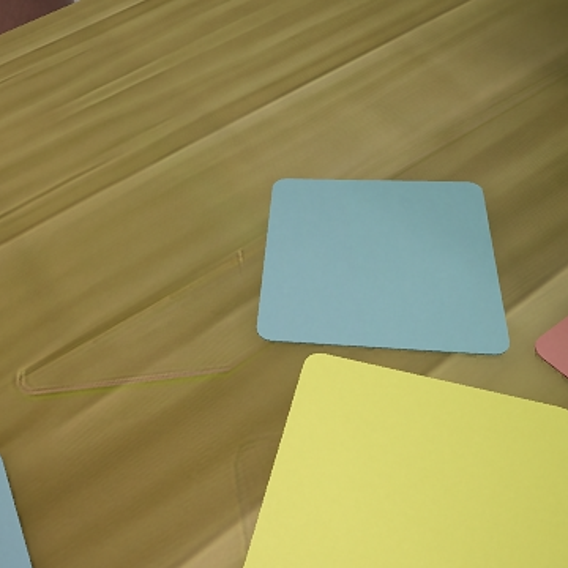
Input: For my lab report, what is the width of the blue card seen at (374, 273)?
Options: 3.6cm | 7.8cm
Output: 7.8cm
